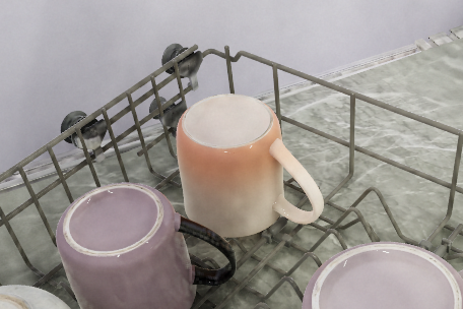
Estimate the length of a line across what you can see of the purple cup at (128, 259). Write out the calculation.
Actual span ≈ 9.7 cm
Edges: (78, 302), (181, 215)
Apparent span = √((181 − 78)² + (302 − 215)²) = 135 px
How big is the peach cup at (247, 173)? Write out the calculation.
Actual span ≈ 11.6 cm
Edges: (231, 93), (259, 231)
Apparent span = √((259 − 231)² + (231 − 93)²) = 141 px
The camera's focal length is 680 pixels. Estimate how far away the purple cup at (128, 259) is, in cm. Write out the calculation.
Distance = focal length × actual span / apparent span = 680 × 9.7 / 135 = 48.9 cm
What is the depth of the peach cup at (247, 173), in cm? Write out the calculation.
Distance = focal length × actual span / apparent span = 680 × 11.6 / 141 = 55.9 cm
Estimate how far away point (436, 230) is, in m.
0.570
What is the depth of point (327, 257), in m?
0.569
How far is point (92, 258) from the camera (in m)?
0.450
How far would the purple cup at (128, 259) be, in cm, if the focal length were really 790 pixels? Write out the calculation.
Distance = focal length × actual span / apparent span = 790 × 9.7 / 135 = 56.8 cm
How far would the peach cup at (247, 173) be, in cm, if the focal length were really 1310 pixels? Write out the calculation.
Distance = focal length × actual span / apparent span = 1310 × 11.6 / 141 = 107.8 cm
